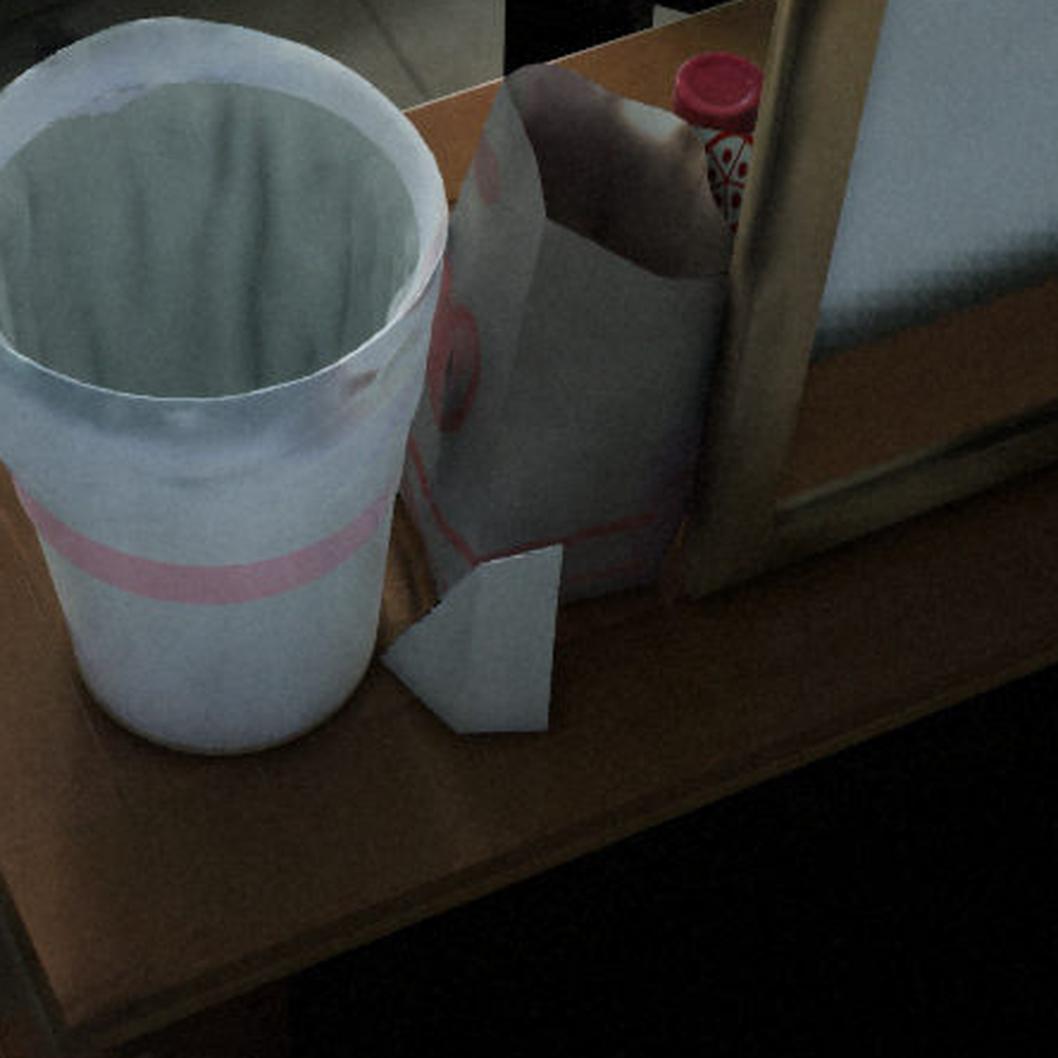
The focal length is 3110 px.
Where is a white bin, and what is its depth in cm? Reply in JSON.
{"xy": [239, 227], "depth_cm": 154.4}
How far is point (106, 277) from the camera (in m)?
1.550
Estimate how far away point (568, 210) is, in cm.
160.3
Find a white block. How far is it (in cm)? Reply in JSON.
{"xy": [484, 675], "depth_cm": 159.4}
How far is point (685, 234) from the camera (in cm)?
153.1
